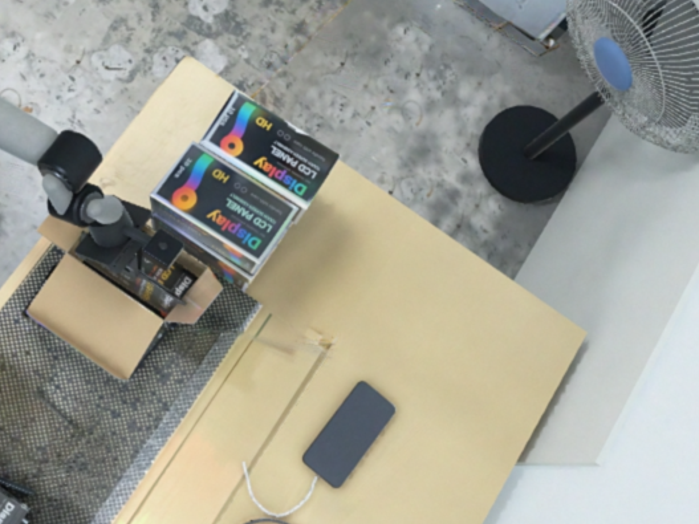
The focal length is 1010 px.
How far are the open cardboard box seen at column 101, row 333 and the spot at column 593, row 94 from each other? Reply in plain English. Straight-line distance, the open cardboard box seen at column 101, row 333 to the spot at column 593, row 94: 1.23 meters.
How far from the camera would you say the open cardboard box seen at column 101, row 333 is? Answer in a sentence. The camera sees the open cardboard box seen at column 101, row 333 at a depth of 1.49 meters.
depth of the spot at column 551, row 325
Answer in a sentence. The depth of the spot at column 551, row 325 is 1.72 meters.
